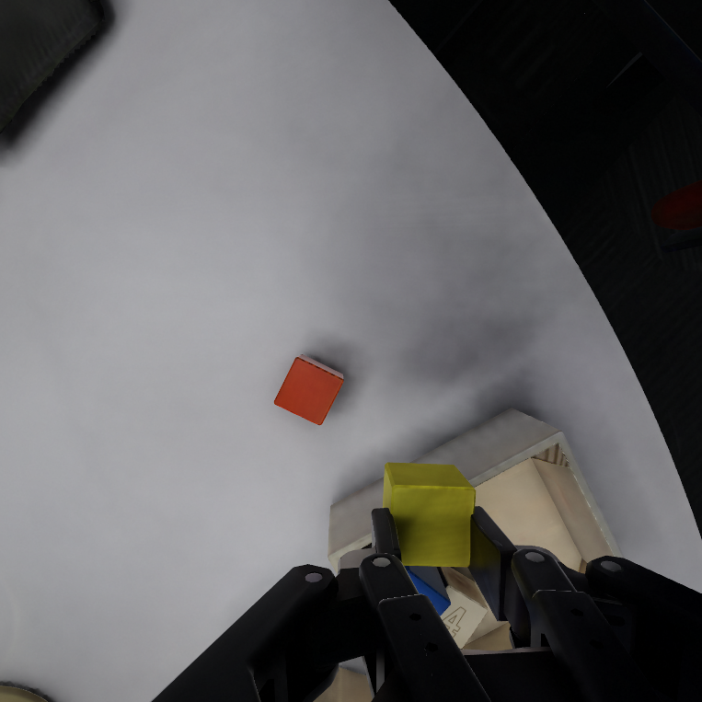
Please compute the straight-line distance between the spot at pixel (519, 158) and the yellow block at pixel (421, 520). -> I'd say 93.0 cm.
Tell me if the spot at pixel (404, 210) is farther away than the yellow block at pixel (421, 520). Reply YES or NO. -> YES.
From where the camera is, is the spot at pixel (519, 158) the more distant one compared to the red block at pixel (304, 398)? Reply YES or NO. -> YES.
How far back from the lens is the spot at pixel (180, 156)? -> Approximately 25.5 cm.
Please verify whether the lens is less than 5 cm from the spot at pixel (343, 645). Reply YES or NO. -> NO.
